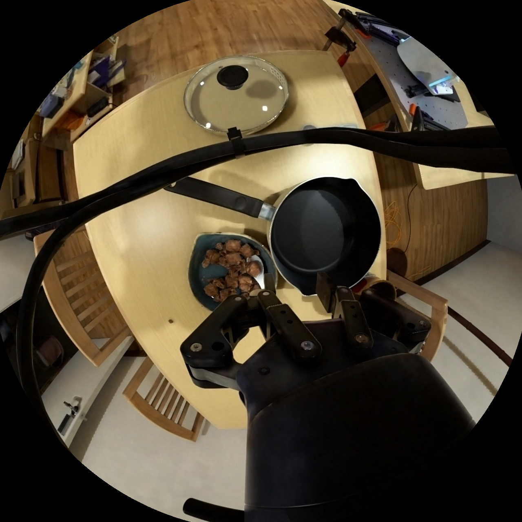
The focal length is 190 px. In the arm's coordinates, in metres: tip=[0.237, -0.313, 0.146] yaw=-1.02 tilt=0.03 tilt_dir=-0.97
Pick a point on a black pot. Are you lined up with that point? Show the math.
Black pot: pixel (338, 248)
Where the gripper would land: (272, 238)
Gap right in the picture ≈ 0.143 m
Gap up in the picture ≈ -0.023 m
Picture right, in the arm's axes = (cos(yaw), sin(yaw)) = (cos(-1.02), sin(-1.02)) = (0.523, -0.852)
Picture up, in the arm's axes = (-sin(yaw), cos(yaw)) = (0.852, 0.523)
Move = gap right × picture right + gap up × picture up = 0.143 × (0.523, -0.852) + (-0.023) × (0.852, 0.523) = (0.055, -0.134) m
Target = tip + move = (0.237, -0.313) + (0.055, -0.134) = (0.292, -0.447) m
Distance to move = √(0.055² + (-0.134)²) = 0.145 m
Lined up (within 0.02 m)? 0.145 ≥ 0.02, so no
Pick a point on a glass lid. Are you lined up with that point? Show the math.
Glass lid: pixel (216, 105)
Where the gripper would land: (272, 238)
Gap right in the picture ≈ -0.101 m
Gap up in the picture ≈ 0.262 m
Picture right, in the arm's axes = (cos(yaw), sin(yaw)) = (cos(-1.02), sin(-1.02)) = (0.523, -0.852)
Picture up, in the arm's axes = (-sin(yaw), cos(yaw)) = (0.852, 0.523)
Move = gap right × picture right + gap up × picture up = -0.101 × (0.523, -0.852) + 0.262 × (0.852, 0.523) = (0.170, 0.223) m
Target = tip + move = (0.237, -0.313) + (0.170, 0.223) = (0.407, -0.090) m
Distance to move = √(0.170² + 0.223²) = 0.280 m
Lined up (within 0.02 m)? 0.280 ≥ 0.02, so no
